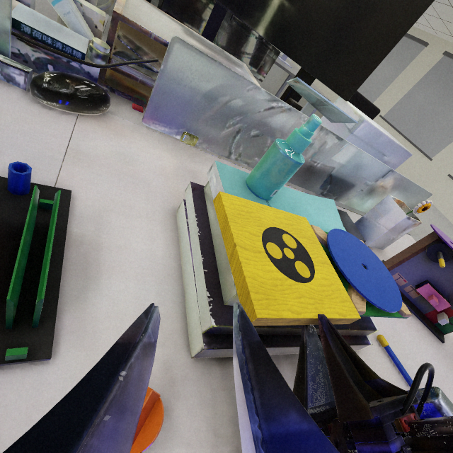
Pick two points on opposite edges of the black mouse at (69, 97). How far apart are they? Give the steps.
Physical size ≈ 6.0 cm
Opposite edges: (66, 111), (75, 74)
Size in pixels = √((75 − 66)² + (111 − 74)²) = 38 px
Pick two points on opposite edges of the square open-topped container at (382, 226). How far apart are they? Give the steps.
Physical size ≈ 11.9 cm
Opposite edges: (372, 207), (398, 239)
Size in pixels = √((398 − 372)² + (239 − 207)²) = 41 px
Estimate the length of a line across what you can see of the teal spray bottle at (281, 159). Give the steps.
Physical size ≈ 11.9 cm
Opposite edges: (252, 193), (319, 118)
Size in pixels = √((319 − 252)² + (193 − 118)²) = 101 px
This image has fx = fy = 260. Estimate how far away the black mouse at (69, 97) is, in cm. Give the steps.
Depth = focal length × physical size ÷ size in pixels = 260 × 6.0 ÷ 38 = 41.1 cm
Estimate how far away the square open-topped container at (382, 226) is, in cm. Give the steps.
Depth = focal length × physical size ÷ size in pixels = 260 × 11.9 ÷ 41 = 75.5 cm
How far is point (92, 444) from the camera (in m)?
0.062
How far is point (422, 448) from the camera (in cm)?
15.9
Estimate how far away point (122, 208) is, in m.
0.345
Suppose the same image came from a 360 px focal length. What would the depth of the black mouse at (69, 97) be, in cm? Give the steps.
Depth = focal length × physical size ÷ size in pixels = 360 × 6.0 ÷ 38 = 56.8 cm
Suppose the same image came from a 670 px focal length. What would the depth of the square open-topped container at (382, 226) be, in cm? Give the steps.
Depth = focal length × physical size ÷ size in pixels = 670 × 11.9 ÷ 41 = 194.5 cm
